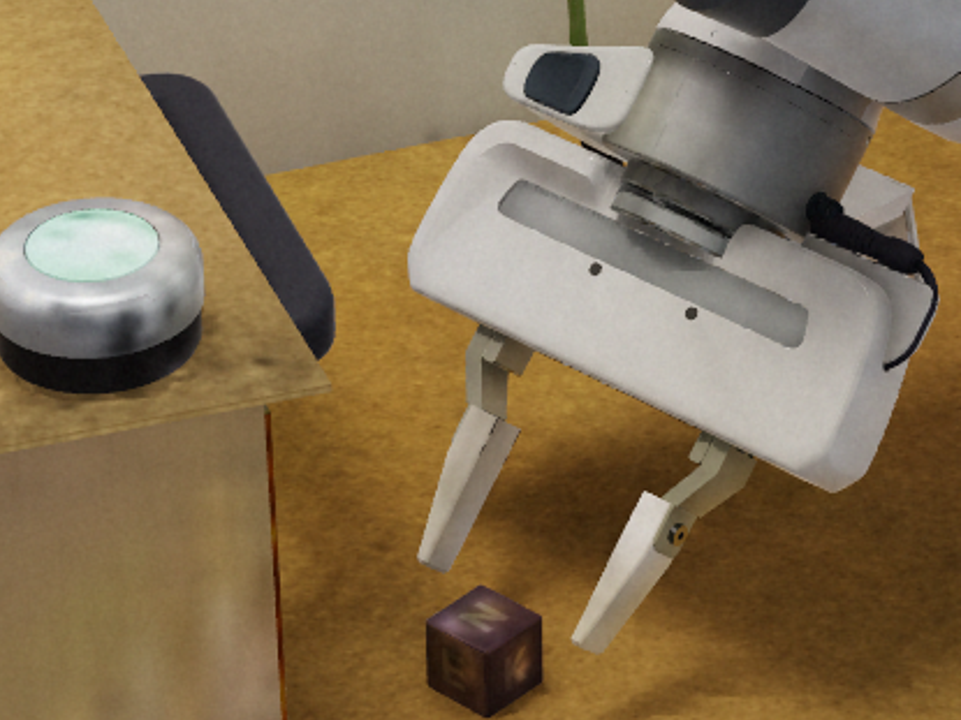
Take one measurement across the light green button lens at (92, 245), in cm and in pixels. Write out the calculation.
Actual span ≈ 4.4 cm
Opposite edges: (25, 245), (157, 245)
Apparent span = 157 − 25 = 132 px
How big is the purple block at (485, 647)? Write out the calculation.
Actual span ≈ 5.0 cm
Opposite edges: (485, 586), (485, 717)
Apparent span = 717 − 586 = 131 px
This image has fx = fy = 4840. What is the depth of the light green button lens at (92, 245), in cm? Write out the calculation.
Distance from the camera = focal length × actual span ÷ apparent span = 4840 × 4.4 ÷ 132 = 161.3 cm
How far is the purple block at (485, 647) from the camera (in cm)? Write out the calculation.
Distance from the camera = focal length × actual span ÷ apparent span = 4840 × 5.0 ÷ 131 = 184.7 cm
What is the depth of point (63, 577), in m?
1.62
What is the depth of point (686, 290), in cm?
174.5
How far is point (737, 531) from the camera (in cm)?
186.7
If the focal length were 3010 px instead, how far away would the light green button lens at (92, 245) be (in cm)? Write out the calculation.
Distance from the camera = focal length × actual span ÷ apparent span = 3010 × 4.4 ÷ 132 = 100.3 cm
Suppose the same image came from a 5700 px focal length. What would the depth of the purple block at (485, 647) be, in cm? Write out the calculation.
Distance from the camera = focal length × actual span ÷ apparent span = 5700 × 5.0 ÷ 131 = 217.6 cm
